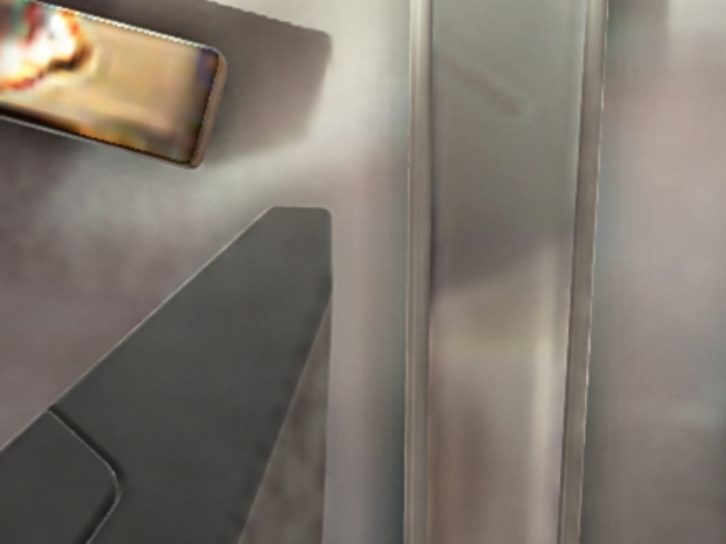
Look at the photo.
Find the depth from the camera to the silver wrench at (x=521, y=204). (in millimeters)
124
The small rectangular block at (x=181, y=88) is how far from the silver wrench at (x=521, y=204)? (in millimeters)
26
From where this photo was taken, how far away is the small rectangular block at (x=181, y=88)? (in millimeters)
121
